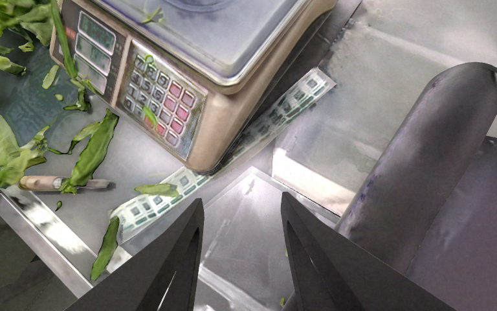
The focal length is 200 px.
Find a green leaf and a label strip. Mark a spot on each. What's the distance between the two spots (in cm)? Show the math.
Green leaf: pixel (54, 8), depth ≈ 29.1 cm
Label strip: pixel (238, 153), depth ≈ 28.6 cm
Difference across the image ≈ 33.6 cm
Depth difference = 29.1 - 28.6 = 0.5 cm
Straight-line distance = √(difference across the image² + depth difference²) = √(33.6² + 0.5²) = 33.6 cm
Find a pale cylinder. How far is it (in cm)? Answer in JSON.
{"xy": [43, 184], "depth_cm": 28.8}
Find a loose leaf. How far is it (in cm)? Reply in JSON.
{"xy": [75, 106], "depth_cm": 31.7}
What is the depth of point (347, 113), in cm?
28.0
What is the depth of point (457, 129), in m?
0.162
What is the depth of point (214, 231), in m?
0.271
